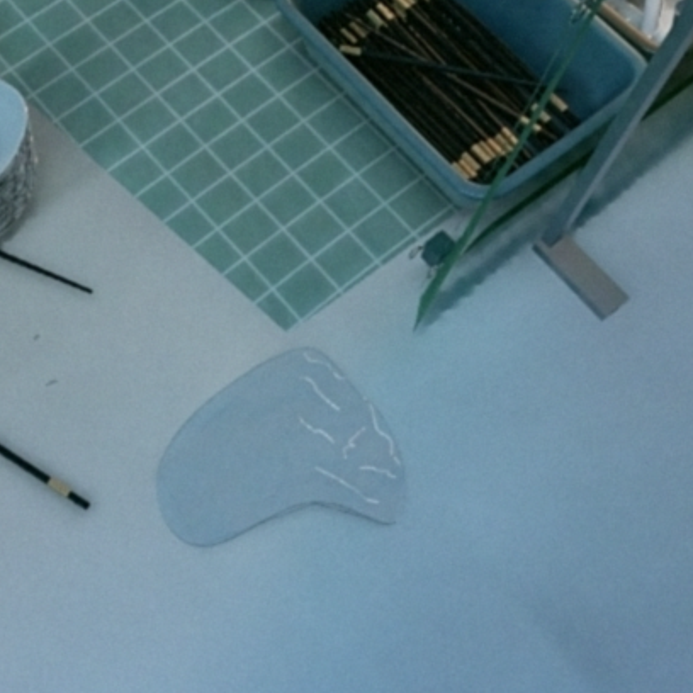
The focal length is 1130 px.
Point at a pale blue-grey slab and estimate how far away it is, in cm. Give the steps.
Pixel: (252, 466)
Opposite edges: (161, 458), (390, 430)
Size in pixels = √((390 − 161)² + (458 − 430)²) = 231 px
True size ≈ 19.8 cm
Distance = focal length × true size ÷ size in pixels = 1130 × 19.8 ÷ 231 = 96.9 cm
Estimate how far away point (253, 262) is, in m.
1.048
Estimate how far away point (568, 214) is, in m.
0.976
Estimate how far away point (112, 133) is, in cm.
111.5
